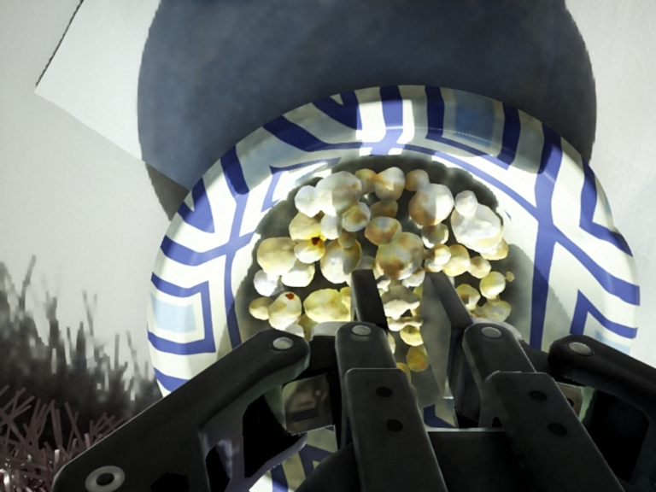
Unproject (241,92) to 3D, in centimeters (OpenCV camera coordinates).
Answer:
(-2.7, -4.9, 17.3)

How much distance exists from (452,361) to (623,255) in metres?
0.06

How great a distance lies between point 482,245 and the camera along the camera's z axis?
0.580ft

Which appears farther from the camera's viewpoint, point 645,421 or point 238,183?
point 238,183

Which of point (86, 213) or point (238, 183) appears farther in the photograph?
point (86, 213)

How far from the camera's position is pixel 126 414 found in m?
0.22

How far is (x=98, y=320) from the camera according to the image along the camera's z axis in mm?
201

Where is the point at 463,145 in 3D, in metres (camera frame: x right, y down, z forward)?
(0.037, -0.028, 0.150)

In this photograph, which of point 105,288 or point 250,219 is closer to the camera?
point 250,219

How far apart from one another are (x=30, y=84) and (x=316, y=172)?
0.09 metres

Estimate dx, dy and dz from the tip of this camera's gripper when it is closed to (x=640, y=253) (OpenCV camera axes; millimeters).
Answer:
(90, -14, 22)

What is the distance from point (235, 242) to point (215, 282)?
1.4 cm

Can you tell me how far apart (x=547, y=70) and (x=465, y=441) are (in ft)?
0.41

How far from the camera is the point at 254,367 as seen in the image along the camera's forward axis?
4.39 inches

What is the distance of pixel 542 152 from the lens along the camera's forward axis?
0.472 feet

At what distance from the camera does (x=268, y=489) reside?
18.1 cm

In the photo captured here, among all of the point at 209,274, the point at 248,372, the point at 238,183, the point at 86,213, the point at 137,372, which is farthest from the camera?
the point at 137,372

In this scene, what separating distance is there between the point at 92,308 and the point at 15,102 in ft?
0.24

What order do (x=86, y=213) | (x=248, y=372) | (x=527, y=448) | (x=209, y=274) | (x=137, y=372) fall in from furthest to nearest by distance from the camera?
(x=137, y=372) > (x=86, y=213) > (x=209, y=274) > (x=248, y=372) > (x=527, y=448)

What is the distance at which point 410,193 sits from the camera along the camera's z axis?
185 millimetres

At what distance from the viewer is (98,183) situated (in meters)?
0.18

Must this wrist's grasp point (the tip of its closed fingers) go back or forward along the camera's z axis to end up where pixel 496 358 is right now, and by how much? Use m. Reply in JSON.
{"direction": "back", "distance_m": 0.056}

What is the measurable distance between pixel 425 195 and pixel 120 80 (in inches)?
4.02

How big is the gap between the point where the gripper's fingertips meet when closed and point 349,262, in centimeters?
1.9

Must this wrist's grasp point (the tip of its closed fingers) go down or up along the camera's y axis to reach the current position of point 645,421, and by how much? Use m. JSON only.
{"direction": "down", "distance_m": 0.020}

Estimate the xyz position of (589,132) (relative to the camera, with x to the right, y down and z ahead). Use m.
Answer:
(0.086, -0.037, 0.179)

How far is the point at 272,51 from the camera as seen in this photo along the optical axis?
0.556ft
